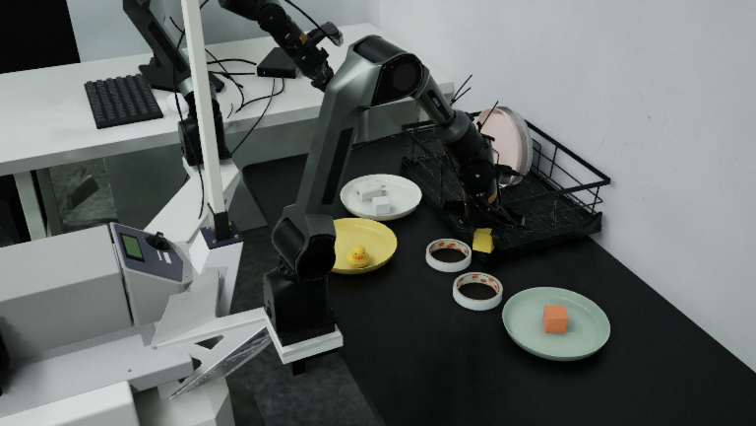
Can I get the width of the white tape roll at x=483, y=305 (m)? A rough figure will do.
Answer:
roughly 0.1 meters
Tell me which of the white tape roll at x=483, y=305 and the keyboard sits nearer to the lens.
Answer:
the white tape roll
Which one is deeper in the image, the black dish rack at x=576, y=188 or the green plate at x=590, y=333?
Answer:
the black dish rack
